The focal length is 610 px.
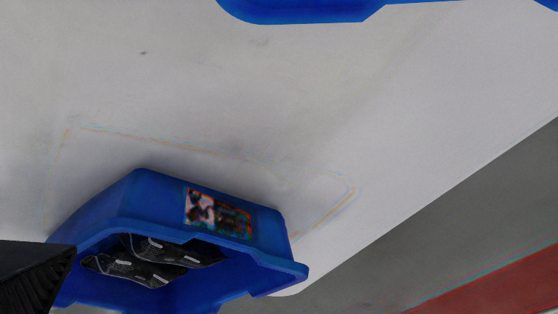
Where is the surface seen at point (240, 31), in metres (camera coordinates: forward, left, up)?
(0.433, 0.027, 0.088)

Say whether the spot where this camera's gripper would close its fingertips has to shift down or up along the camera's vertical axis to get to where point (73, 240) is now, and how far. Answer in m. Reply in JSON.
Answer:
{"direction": "down", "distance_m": 0.100}

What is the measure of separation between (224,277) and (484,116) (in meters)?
0.41

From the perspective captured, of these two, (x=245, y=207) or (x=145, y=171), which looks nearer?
(x=145, y=171)

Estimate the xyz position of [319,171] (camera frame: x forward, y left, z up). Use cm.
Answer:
(62.1, -4.1, -1.5)

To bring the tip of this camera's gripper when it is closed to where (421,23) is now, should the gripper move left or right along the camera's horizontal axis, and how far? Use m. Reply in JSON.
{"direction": "right", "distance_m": 0.166}

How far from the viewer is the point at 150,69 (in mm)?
473

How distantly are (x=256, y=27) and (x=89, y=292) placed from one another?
526 millimetres

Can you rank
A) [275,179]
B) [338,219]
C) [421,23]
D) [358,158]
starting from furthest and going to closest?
[338,219] → [275,179] → [358,158] → [421,23]

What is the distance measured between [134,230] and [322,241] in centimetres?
30.9

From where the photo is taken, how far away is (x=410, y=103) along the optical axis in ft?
1.67

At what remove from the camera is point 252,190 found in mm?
662

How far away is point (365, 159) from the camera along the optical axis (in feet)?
1.96

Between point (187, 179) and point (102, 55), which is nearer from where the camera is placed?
point (102, 55)

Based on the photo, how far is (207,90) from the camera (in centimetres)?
49.7

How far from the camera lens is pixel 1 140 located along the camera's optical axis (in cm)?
57.4

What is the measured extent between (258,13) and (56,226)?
0.56 metres

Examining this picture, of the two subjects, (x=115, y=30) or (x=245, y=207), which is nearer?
(x=115, y=30)

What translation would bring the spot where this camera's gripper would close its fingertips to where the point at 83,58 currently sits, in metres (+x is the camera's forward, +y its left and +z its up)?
(0.269, 0.079, 0.057)

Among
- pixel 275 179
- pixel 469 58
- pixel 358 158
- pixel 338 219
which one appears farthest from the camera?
pixel 338 219

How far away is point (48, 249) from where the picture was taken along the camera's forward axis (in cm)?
17.3

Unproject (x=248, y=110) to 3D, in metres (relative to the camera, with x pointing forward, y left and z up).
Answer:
(0.522, 0.026, 0.040)

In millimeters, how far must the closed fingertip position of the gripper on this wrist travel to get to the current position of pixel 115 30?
255

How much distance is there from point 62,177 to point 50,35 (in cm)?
23.6

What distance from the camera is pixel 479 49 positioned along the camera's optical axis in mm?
447

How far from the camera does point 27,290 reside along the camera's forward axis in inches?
6.08

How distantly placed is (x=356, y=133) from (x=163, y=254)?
293 millimetres
